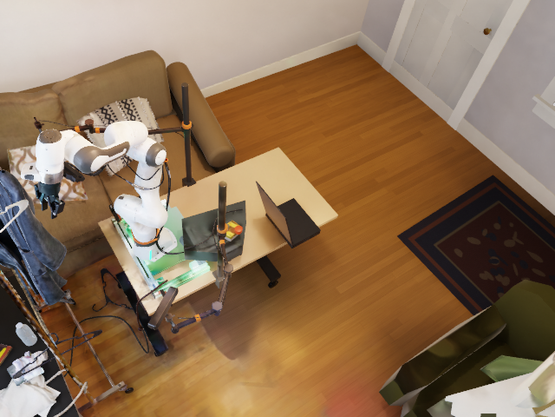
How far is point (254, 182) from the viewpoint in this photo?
9.555ft

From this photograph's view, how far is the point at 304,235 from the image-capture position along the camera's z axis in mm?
2683

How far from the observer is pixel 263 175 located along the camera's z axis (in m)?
2.953

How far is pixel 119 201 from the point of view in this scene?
7.249ft

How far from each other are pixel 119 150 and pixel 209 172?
1.503 meters

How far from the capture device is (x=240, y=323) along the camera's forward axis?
313.8 cm

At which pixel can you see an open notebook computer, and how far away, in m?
(290, 227), 2.707 m

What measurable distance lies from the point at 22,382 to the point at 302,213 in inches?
64.62

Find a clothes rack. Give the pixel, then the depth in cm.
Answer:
(29, 316), 170.8 cm

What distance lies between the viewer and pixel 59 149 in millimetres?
1601

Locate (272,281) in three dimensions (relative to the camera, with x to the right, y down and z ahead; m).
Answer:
(-0.032, 0.479, 3.194)

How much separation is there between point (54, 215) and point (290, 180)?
1499mm

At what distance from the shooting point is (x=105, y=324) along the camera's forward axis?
3.030 m

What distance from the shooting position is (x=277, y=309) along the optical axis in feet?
10.585

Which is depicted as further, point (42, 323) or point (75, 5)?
point (75, 5)

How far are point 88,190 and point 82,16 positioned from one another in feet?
3.772

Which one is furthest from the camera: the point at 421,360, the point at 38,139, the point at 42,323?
the point at 421,360

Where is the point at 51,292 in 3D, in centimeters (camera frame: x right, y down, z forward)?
(-106.2, 39.3, 227.0)

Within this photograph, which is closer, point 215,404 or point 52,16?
point 215,404
